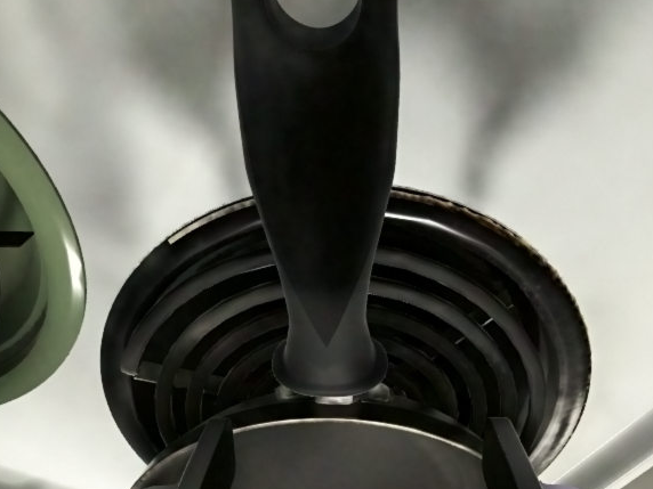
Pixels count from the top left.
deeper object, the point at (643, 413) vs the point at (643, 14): the point at (643, 413)
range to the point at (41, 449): 0.286 metres
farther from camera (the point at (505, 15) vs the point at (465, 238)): the point at (465, 238)
